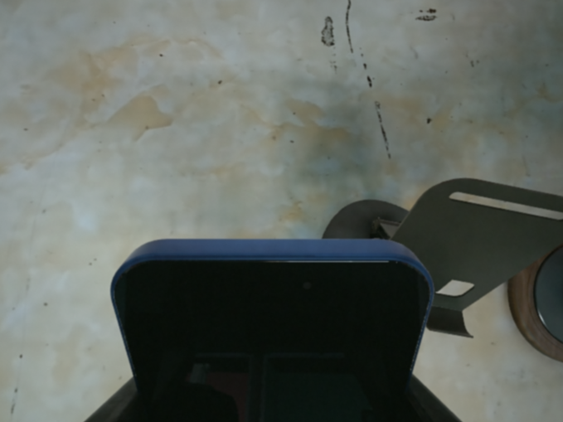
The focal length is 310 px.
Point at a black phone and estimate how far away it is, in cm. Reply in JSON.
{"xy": [279, 386], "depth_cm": 8.0}
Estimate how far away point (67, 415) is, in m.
0.20
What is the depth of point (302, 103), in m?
0.22
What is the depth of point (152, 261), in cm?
6.3
